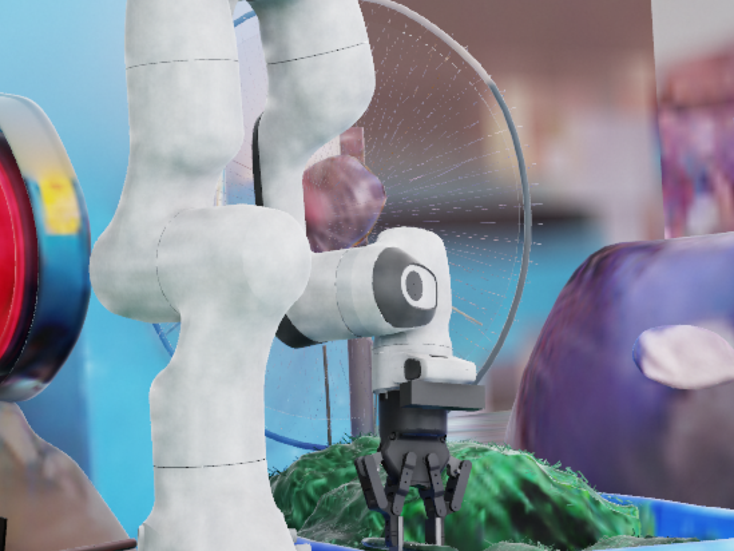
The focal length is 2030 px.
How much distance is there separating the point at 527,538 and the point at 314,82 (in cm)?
62.5

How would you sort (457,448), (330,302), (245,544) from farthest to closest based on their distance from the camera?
(457,448)
(330,302)
(245,544)

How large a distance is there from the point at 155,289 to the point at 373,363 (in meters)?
0.342

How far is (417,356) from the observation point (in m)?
2.155

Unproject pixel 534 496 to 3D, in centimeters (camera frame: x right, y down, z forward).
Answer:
(19.4, 25.7, 235.5)

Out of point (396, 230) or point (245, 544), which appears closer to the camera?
point (245, 544)

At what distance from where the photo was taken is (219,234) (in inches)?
74.72

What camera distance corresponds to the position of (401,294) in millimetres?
2113

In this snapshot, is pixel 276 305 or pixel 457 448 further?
pixel 457 448

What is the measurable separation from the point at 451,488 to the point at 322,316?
24.7 centimetres

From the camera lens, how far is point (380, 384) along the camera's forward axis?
219.0 cm

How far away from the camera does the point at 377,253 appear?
2123mm

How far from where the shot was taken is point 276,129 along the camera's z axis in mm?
2114

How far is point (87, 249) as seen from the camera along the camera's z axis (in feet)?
7.957

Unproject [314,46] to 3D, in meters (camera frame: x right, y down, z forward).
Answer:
(-0.053, -0.233, 2.062)

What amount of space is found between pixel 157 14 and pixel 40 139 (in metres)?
0.562

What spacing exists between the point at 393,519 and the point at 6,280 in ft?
1.997

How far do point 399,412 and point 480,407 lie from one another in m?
0.088

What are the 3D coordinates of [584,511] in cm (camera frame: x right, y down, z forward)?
(25.7, 27.8, 238.7)

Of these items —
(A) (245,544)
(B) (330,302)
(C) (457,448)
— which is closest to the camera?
(A) (245,544)

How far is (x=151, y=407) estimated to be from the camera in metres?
1.963

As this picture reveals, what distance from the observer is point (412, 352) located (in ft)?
7.145

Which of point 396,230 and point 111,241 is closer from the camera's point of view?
point 111,241
